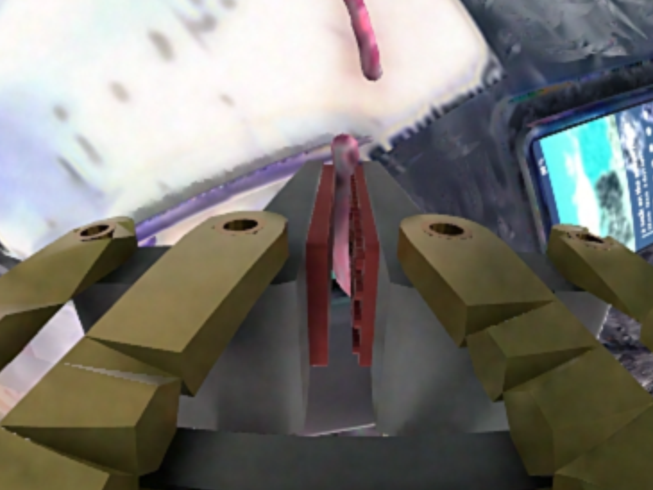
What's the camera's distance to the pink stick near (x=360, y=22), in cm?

I'd estimate 11.5 cm.

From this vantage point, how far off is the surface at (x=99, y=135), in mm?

I'd say 126 mm.

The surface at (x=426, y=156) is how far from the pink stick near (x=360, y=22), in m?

It's about 0.055 m.

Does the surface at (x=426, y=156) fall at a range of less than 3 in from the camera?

no

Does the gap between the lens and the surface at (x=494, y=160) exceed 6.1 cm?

yes

